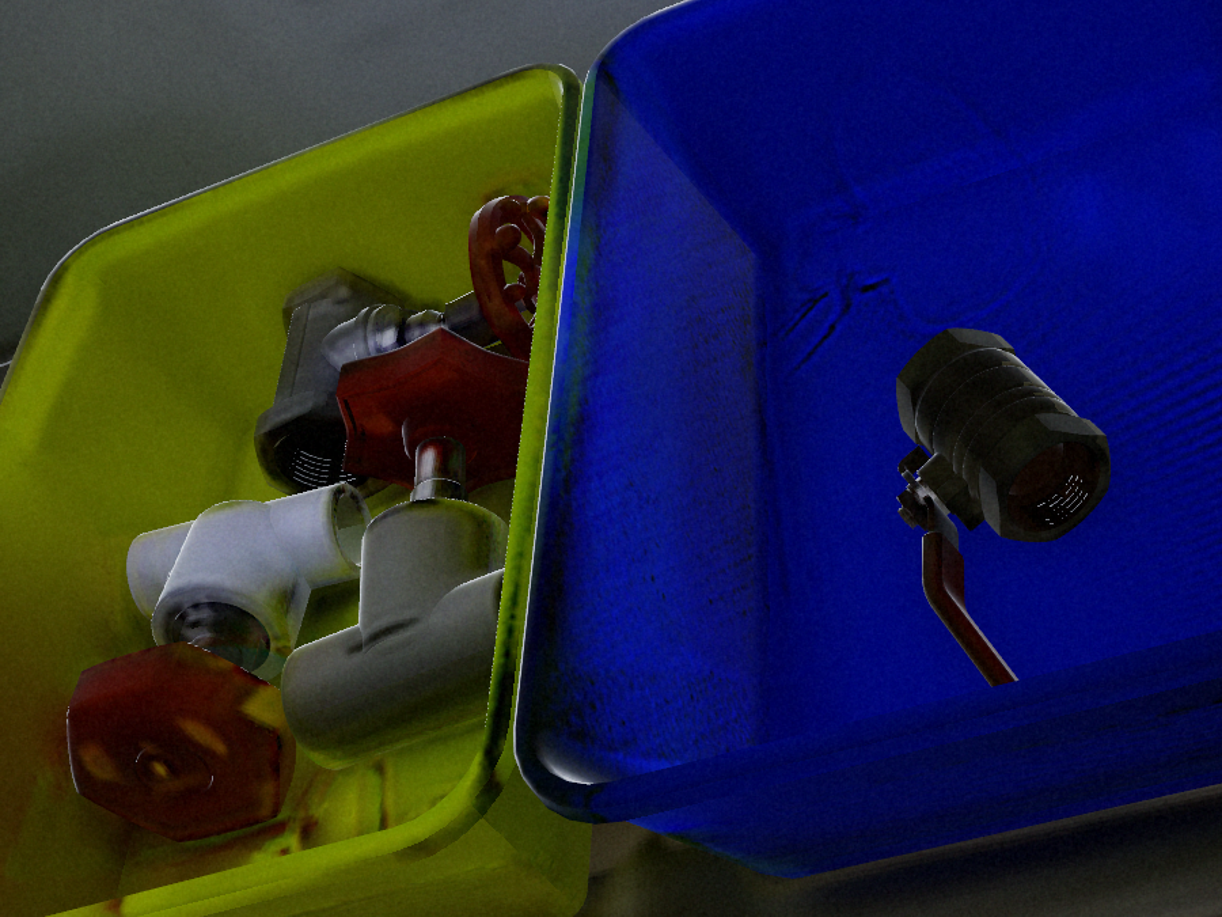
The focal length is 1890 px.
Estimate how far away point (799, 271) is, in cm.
54.5
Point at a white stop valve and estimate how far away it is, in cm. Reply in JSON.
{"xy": [231, 753], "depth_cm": 46.3}
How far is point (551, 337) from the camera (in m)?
0.442
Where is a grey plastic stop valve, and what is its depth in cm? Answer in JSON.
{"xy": [432, 575], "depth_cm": 46.3}
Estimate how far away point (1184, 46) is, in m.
0.507
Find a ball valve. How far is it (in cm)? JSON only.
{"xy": [947, 397], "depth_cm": 44.0}
